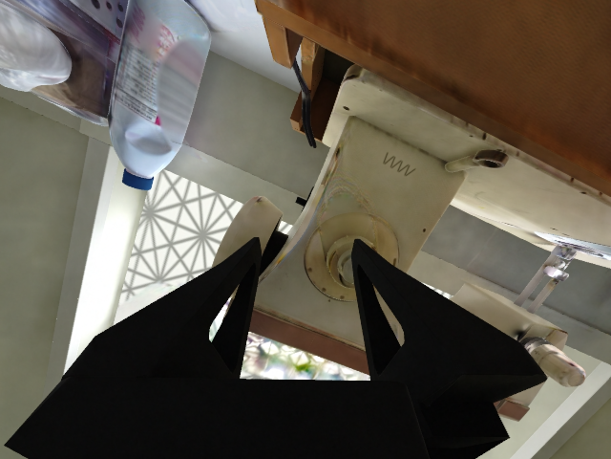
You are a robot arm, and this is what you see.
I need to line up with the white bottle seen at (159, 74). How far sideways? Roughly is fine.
Left 0.18 m.

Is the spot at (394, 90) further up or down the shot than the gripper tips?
Up.

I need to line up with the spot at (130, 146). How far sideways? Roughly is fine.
Left 0.23 m.

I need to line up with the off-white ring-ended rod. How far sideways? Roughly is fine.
Right 0.10 m.

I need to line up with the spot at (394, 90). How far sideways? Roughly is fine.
Right 0.04 m.

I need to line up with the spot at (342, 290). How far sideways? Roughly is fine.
Right 0.03 m.

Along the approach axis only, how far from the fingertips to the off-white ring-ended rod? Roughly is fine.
Around 0.02 m.

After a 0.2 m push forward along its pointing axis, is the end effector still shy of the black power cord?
No.

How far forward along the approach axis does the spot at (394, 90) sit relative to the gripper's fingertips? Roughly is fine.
Around 0.03 m.

